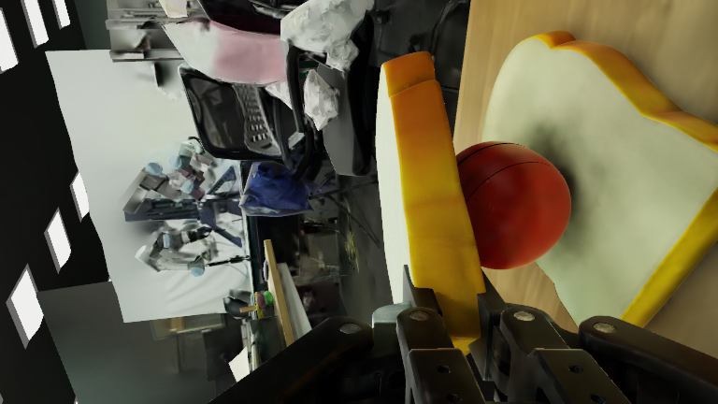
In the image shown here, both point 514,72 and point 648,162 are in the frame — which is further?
point 514,72

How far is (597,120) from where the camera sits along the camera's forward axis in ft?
0.641

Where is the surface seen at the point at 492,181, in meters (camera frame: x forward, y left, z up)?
(0.196, -0.055, 0.008)

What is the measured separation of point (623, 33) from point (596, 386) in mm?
165

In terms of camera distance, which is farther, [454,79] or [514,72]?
[454,79]

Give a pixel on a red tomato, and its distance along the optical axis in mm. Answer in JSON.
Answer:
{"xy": [495, 157], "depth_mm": 204}

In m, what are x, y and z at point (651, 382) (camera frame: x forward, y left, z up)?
(0.114, -0.070, -0.043)

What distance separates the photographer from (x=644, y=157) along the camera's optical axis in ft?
0.577

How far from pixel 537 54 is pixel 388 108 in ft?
0.274

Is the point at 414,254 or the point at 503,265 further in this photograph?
the point at 503,265

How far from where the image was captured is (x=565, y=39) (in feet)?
0.729

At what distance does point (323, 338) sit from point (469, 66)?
25.5cm

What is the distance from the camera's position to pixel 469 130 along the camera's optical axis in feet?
1.087

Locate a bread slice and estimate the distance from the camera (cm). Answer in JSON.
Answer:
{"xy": [437, 242], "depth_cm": 15.4}

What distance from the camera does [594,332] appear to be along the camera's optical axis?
11.7 centimetres

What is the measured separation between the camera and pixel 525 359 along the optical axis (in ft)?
0.348

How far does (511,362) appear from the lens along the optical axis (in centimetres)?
11.6

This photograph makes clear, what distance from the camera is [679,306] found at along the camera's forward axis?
0.188 metres

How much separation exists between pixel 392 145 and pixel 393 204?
0.027 metres
